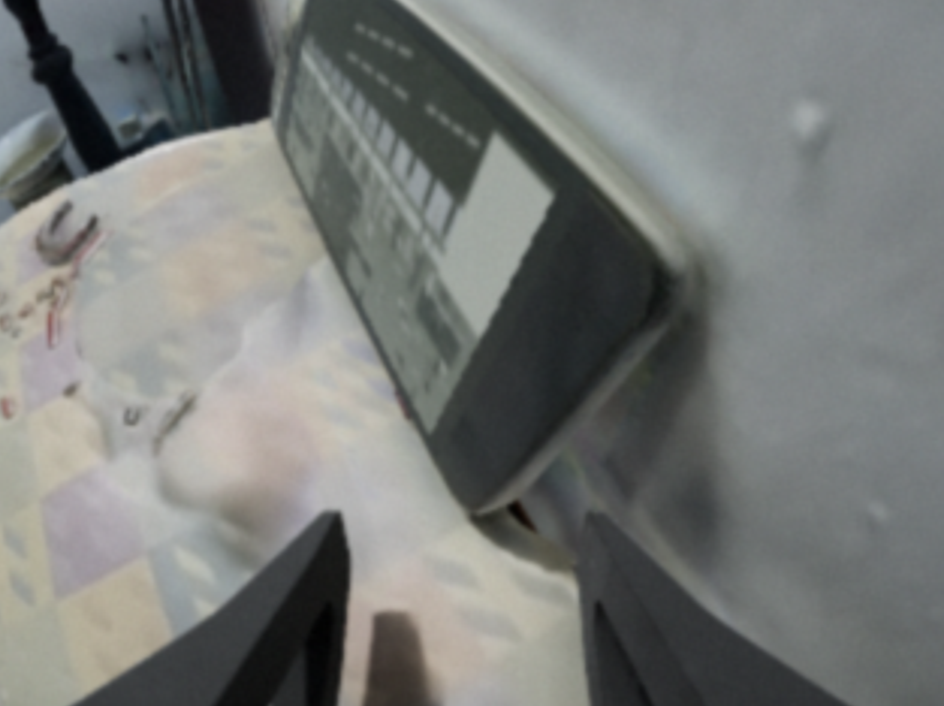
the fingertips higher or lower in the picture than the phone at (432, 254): lower
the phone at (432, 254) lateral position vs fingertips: left by 0.2 inches
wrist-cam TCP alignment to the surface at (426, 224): left by 0.3 inches, up by 1.7 inches
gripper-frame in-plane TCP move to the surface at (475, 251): right by 0.1 inches, up by 1.7 inches
